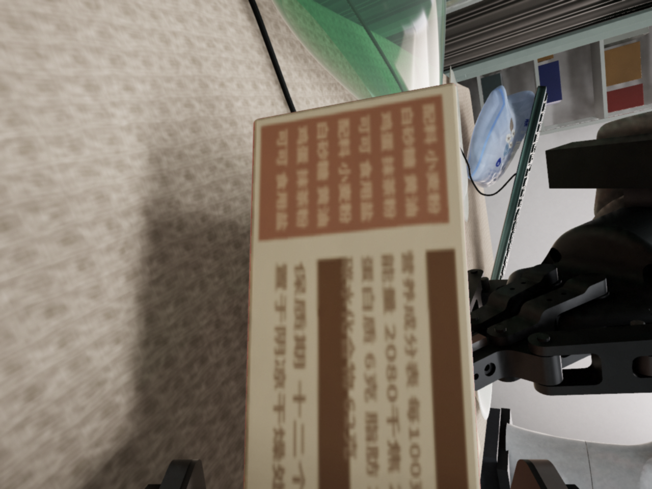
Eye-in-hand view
Q1. What's the camera's distance to the light blue packet at (503, 127)?
A1. 0.677 m

Q2. When you look at this picture and think about how far things are from the camera, which would you say is nearer, the black cable at (271, 51) or the black keyboard at (509, 228)?
A2. the black cable

Q3. Is pixel (242, 380) nearer to the camera than pixel (572, 286), or the other way round?
A3. pixel (242, 380)

Q4. depth check: pixel (289, 346) vs pixel (85, 49), which is farther
A4. pixel (85, 49)

